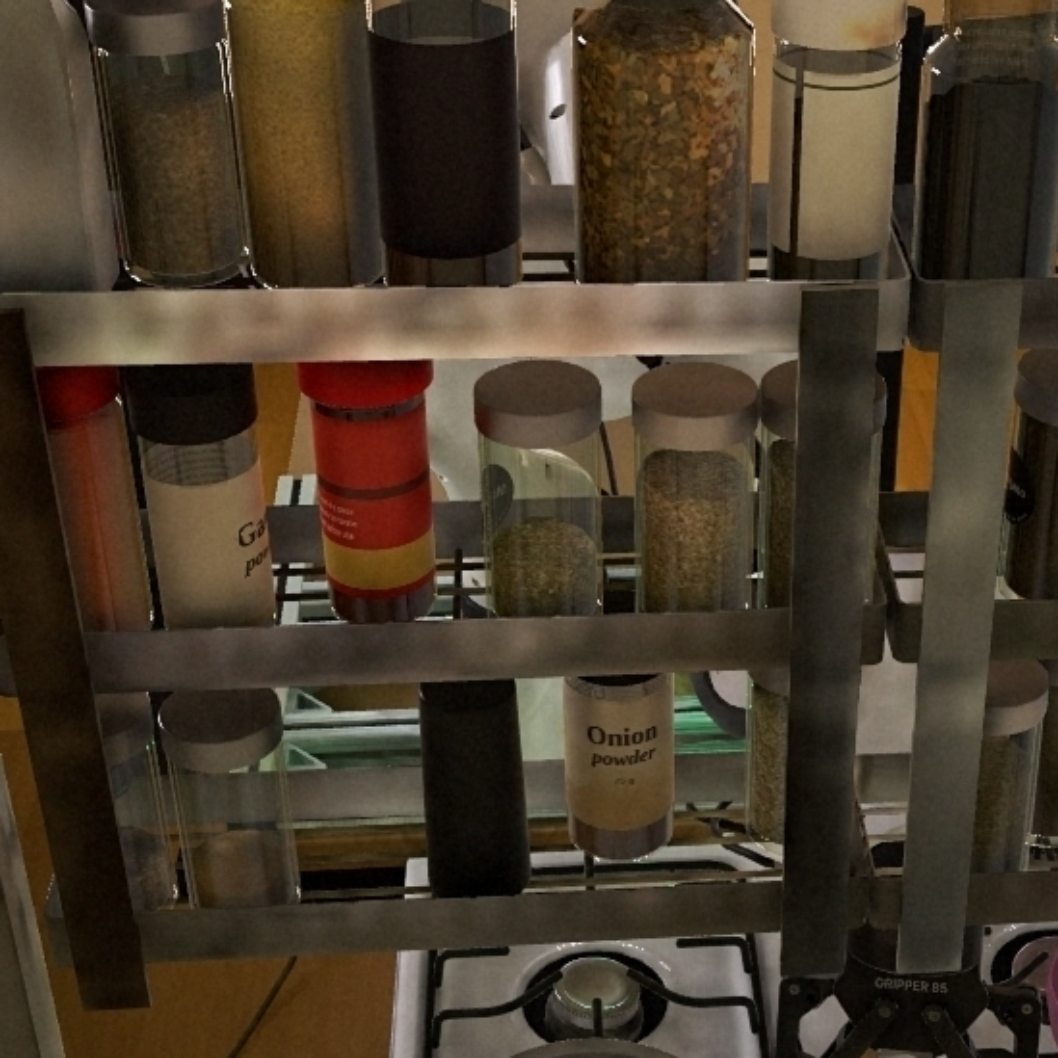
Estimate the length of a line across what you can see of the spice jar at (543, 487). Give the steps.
Physical size ≈ 4.2 cm
Opposite edges: (479, 490), (601, 486)
Size in pixels = √((601 − 479)² + (490 − 486)²) = 122 px
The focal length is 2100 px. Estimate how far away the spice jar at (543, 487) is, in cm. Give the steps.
Distance from the camera = focal length × physical size ÷ size in pixels = 2100 × 4.2 ÷ 122 = 72.3 cm
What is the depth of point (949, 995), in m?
1.13
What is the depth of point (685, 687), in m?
1.84
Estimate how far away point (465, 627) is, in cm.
72.6
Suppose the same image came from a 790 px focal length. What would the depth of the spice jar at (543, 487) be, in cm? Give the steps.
Distance from the camera = focal length × physical size ÷ size in pixels = 790 × 4.2 ÷ 122 = 27.2 cm
